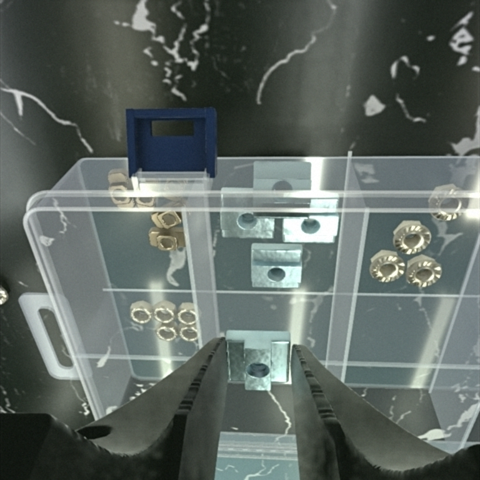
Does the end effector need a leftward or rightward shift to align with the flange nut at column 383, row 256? right
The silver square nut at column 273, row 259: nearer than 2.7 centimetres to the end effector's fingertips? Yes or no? No
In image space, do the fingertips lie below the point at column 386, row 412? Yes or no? No
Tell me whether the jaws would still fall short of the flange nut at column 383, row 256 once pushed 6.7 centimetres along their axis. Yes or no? No
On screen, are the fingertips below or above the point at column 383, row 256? Below
